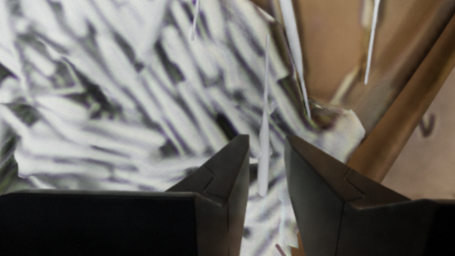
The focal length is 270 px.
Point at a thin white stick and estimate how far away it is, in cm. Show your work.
Position in the image: (265, 156)
Edge pixels: (262, 196), (268, 34)
Size in pixels = √((268 − 262)² + (196 − 34)²) = 162 px
True size ≈ 8.8 cm
Depth = focal length × true size ÷ size in pixels = 270 × 8.8 ÷ 162 = 14.7 cm
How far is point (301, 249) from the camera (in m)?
0.164
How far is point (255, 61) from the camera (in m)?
0.138
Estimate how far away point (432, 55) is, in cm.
13.6
